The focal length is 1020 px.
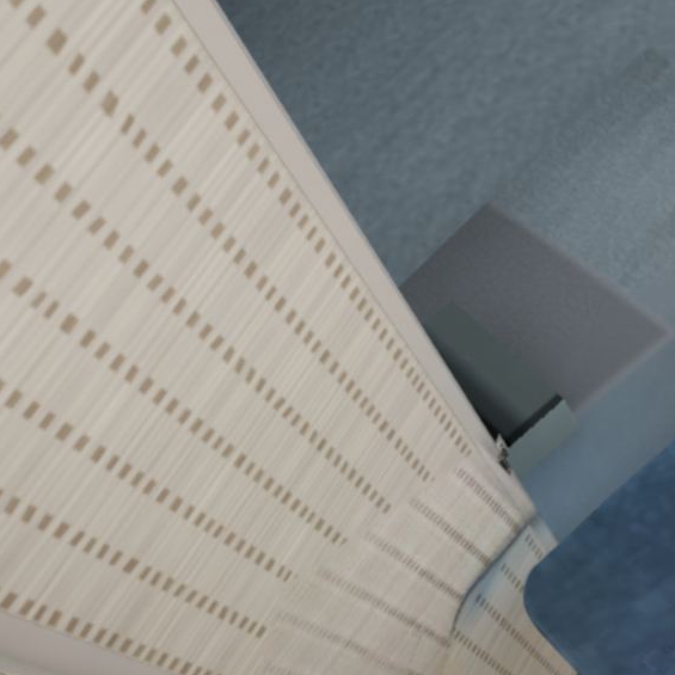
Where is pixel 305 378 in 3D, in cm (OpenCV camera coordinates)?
(-3.1, 4.1, 101.2)

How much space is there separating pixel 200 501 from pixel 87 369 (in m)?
0.201

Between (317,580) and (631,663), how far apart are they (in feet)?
1.282

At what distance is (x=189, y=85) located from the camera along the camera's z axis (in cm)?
80.2

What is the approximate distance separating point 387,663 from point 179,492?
51.8cm

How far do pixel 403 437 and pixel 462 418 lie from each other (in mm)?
110

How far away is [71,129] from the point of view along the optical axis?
2.443 feet

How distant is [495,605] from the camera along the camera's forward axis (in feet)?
4.909

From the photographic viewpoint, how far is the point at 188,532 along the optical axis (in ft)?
3.171

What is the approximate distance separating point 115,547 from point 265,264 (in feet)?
0.927

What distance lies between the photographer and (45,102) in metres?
0.725

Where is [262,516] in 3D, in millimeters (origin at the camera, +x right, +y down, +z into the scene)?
(-76, 182, 1036)

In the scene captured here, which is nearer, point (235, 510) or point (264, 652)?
point (235, 510)

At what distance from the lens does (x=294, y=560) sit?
110.0 centimetres

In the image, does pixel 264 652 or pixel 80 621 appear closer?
pixel 80 621

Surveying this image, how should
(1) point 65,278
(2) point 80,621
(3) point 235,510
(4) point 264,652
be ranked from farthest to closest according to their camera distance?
(4) point 264,652, (3) point 235,510, (2) point 80,621, (1) point 65,278

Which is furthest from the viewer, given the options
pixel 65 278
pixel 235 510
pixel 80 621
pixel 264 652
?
pixel 264 652

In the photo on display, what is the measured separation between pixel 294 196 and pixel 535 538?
81.8 cm

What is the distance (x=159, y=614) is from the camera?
976 mm

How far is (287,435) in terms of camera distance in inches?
40.23

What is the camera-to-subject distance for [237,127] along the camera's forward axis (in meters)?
0.848

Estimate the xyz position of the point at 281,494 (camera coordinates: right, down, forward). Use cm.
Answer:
(-5.7, 16.1, 104.6)
